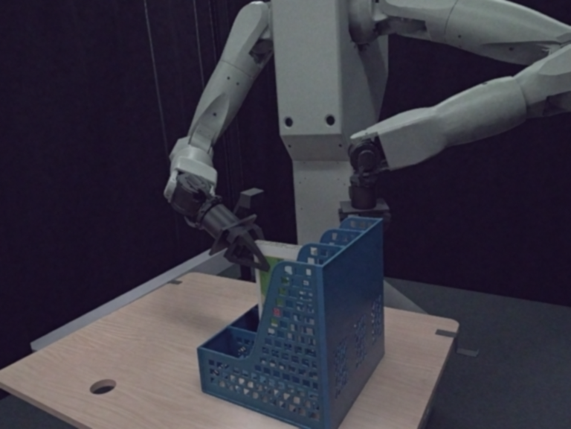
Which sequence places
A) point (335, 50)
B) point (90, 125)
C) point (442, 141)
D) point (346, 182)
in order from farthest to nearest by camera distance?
point (90, 125) → point (346, 182) → point (335, 50) → point (442, 141)

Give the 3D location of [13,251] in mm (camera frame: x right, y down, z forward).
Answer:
(-1208, 163, 1948)

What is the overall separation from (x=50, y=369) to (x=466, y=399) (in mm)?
1448

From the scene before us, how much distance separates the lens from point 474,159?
93.82 inches

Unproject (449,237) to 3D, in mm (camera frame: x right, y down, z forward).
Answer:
(940, 130, 2519)

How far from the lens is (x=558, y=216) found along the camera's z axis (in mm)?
2220

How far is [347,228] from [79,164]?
1838 millimetres

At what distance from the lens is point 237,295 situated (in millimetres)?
1188

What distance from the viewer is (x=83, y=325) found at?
85.28 inches

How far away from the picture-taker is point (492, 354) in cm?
193.8

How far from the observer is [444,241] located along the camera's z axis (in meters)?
2.534

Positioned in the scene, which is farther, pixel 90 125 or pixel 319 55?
pixel 90 125

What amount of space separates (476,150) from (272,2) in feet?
5.472

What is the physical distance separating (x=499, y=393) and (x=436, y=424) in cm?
32.4

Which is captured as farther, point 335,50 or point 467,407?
point 467,407

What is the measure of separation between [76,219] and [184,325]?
1.459 meters

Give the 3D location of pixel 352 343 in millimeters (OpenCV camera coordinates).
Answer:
(107, 208, 708)

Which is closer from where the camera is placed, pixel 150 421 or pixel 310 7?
pixel 150 421

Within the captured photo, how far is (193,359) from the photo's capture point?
900 millimetres

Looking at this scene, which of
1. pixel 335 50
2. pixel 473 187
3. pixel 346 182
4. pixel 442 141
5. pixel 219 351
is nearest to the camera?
pixel 219 351

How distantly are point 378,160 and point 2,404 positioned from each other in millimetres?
1876

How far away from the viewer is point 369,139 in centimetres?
95.8

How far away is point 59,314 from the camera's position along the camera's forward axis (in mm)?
2167
